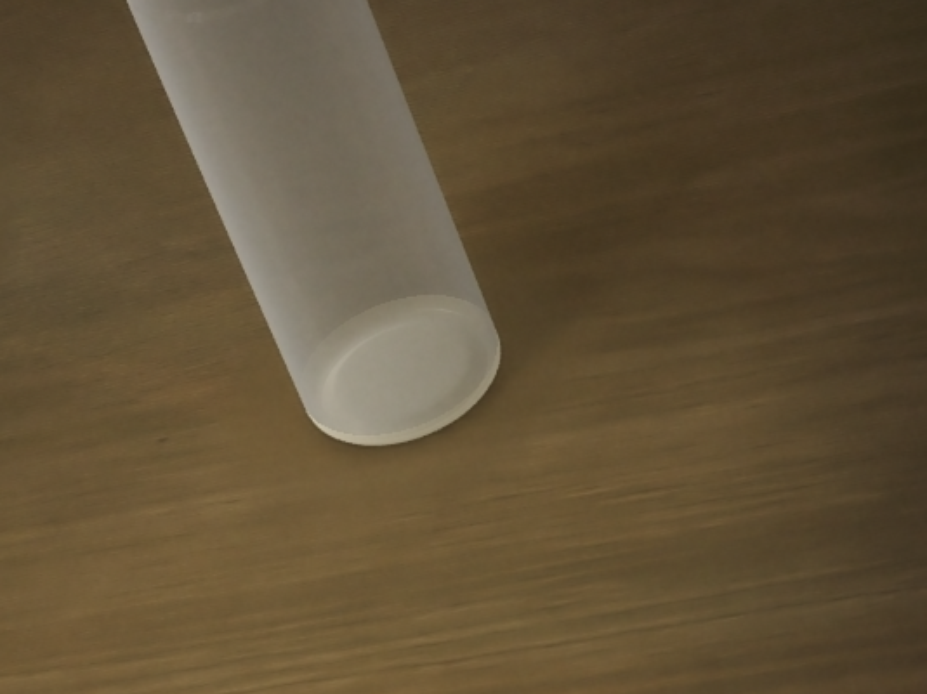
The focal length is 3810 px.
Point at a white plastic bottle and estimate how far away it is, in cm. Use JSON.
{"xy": [278, 129], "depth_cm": 87.0}
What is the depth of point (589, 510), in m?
0.891
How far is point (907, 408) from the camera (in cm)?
87.8
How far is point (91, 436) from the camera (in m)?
0.980
